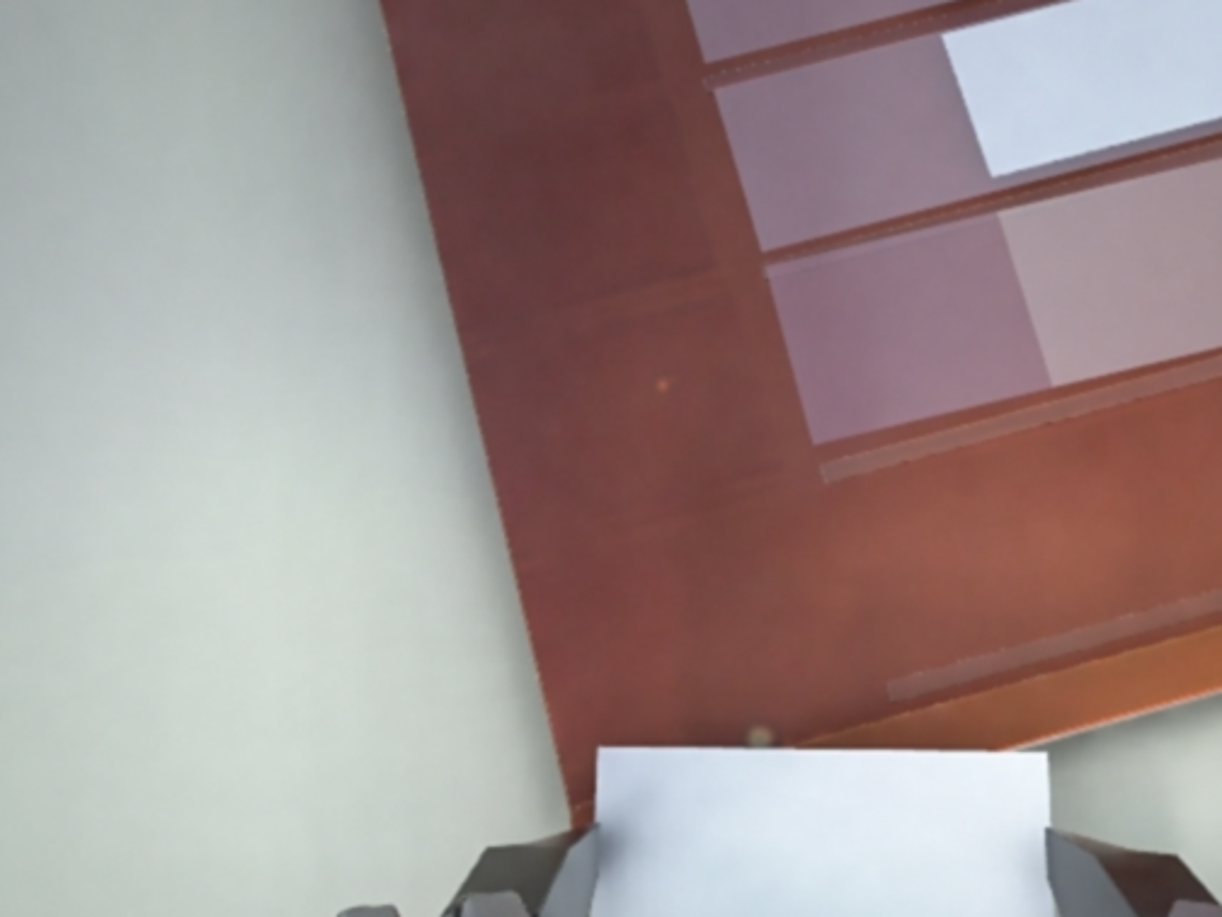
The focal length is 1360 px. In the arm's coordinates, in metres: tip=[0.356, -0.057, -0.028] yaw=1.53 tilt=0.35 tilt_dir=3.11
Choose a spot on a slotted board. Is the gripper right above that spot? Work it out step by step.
Slotted board: at (1191, 590)
Going straight down, the gripper lands at: (815, 844)
Gap right in the image ≈ 0.072 m
Gap up in the image ≈ 0.049 m
Image right, in the arm's axes = (cos(yaw), sin(yaw)) = (cos(1.53), sin(1.53)) = (0.041, 0.999)
Image up, in the arm's axes = (-sin(yaw), cos(yaw)) = (-0.999, 0.041)
Move = gap right × image right + gap up × image up = 0.072 × (0.041, 0.999) + 0.049 × (-0.999, 0.041) = (-0.046, 0.074) m
New position = tip + move = (0.356, -0.057) + (-0.046, 0.074) = (0.310, 0.017) m
Distance to move = √((-0.046)² + 0.074²) = 0.087 m
Lined up (within 0.02 m)? 0.087 ≥ 0.02, so no
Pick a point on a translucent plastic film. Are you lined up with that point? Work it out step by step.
Translucent plastic film: at (988, 304)
Going straight down, the gripper lands at: (815, 844)
Gap right in the image ≈ 0.035 m
Gap up in the image ≈ 0.108 m
Image right, in the arm's axes = (cos(yaw), sin(yaw)) = (cos(1.53), sin(1.53)) = (0.041, 0.999)
Image up, in the arm's axes = (-sin(yaw), cos(yaw)) = (-0.999, 0.041)
Move = gap right × image right + gap up × image up = 0.035 × (0.041, 0.999) + 0.108 × (-0.999, 0.041) = (-0.106, 0.039) m
New position = tip + move = (0.356, -0.057) + (-0.106, 0.039) = (0.250, -0.018) m
Distance to move = √((-0.106)² + 0.039²) = 0.113 m
Lined up (within 0.02 m)? 0.113 ≥ 0.02, so no
